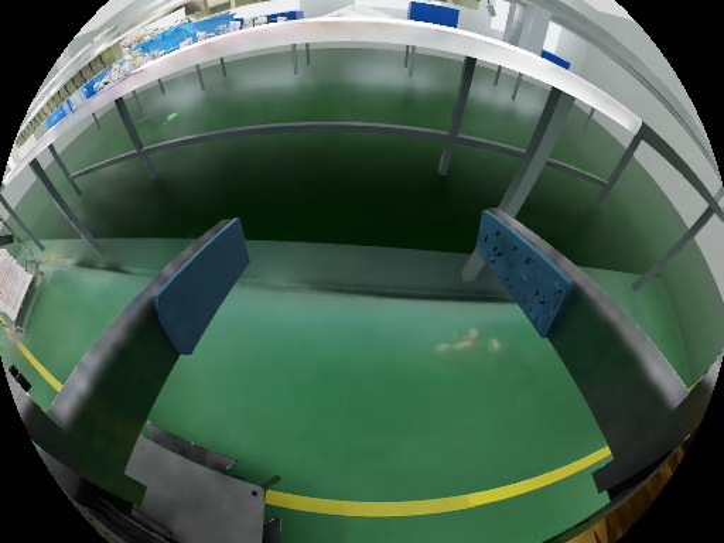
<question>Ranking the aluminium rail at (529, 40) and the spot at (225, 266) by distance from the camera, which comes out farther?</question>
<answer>aluminium rail at (529, 40)</answer>
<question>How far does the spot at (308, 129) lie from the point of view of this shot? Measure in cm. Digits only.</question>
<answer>109.2</answer>
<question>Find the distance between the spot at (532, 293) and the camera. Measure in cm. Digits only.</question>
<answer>6.0</answer>
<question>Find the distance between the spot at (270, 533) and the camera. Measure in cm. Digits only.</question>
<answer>34.6</answer>
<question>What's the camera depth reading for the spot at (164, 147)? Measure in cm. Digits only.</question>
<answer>109.9</answer>
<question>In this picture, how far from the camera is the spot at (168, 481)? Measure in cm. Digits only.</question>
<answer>28.4</answer>
